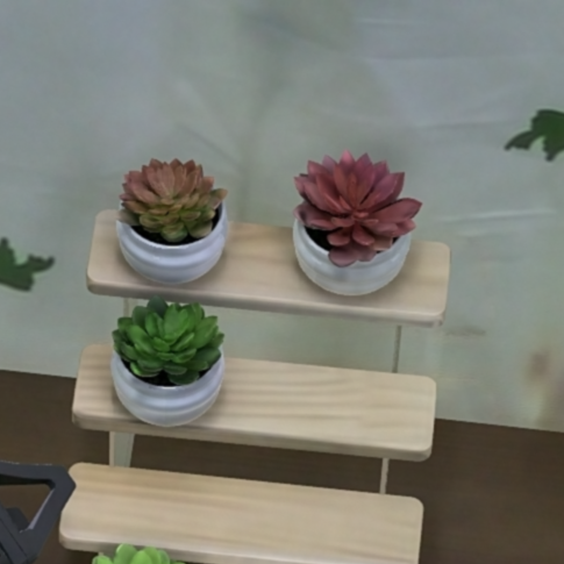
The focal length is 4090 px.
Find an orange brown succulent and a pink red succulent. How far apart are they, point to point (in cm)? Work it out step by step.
Orange brown succulent: at (163, 249), depth ≈ 221.6 cm
Pink red succulent: at (345, 227), depth ≈ 222.6 cm
Difference in the image plane ≈ 10.0 cm
Depth difference = 222.6 - 221.6 = 1.0 cm
Straight-line distance = sqrt(difference in the image plane^2 + depth difference^2) = sqrt(10.0^2 + 1.0^2) = 10.0 cm
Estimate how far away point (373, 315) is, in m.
2.249
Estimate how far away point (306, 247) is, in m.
2.226
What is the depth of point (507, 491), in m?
2.408
